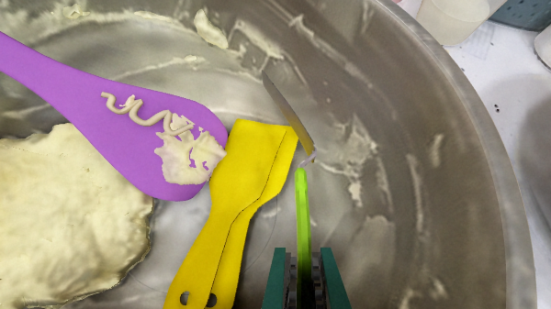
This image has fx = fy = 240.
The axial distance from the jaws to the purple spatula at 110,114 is 10cm.
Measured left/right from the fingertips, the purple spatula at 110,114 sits 14cm to the left.
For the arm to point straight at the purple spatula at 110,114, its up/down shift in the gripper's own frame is 5cm up.
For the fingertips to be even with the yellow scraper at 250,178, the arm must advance 12cm.
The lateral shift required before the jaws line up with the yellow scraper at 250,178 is 4cm to the left.
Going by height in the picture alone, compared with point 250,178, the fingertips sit lower.
